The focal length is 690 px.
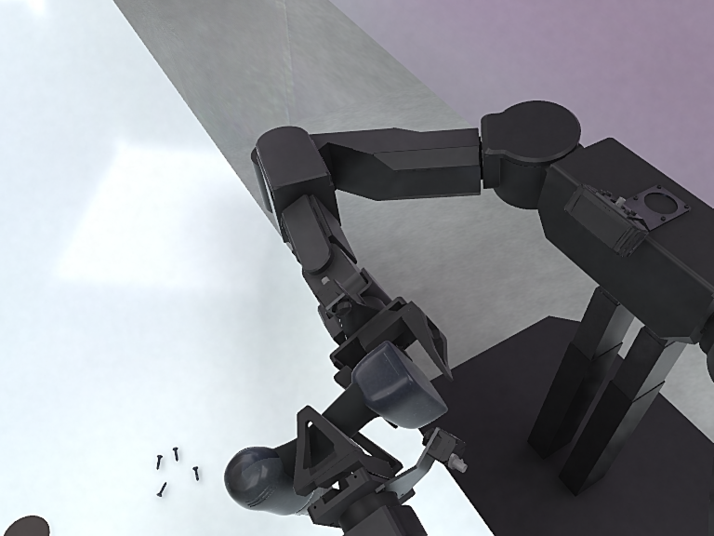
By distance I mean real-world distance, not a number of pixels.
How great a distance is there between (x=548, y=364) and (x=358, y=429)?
104.7 centimetres

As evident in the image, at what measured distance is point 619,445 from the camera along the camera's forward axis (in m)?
1.290

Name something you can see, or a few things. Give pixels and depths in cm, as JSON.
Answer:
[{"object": "dark cordless drill", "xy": [388, 380], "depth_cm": 62.4}]

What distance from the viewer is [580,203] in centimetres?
78.7

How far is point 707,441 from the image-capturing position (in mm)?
1476

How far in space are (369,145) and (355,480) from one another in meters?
0.556

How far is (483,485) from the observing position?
54.79 inches

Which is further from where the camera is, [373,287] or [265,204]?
[265,204]

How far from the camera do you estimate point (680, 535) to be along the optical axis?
1335 millimetres

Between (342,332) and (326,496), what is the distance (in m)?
0.189

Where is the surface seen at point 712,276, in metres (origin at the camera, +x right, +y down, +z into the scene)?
(0.394, 0.010, 0.763)

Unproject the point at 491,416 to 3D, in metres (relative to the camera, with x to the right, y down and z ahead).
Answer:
(0.292, 0.323, 1.500)

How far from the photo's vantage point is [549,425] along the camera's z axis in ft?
4.470

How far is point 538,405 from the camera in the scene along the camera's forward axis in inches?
59.98

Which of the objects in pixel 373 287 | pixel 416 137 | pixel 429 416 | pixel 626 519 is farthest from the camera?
pixel 626 519

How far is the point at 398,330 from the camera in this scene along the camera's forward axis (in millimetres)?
720

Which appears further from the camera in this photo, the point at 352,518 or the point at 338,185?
the point at 338,185

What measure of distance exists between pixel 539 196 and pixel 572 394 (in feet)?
1.497
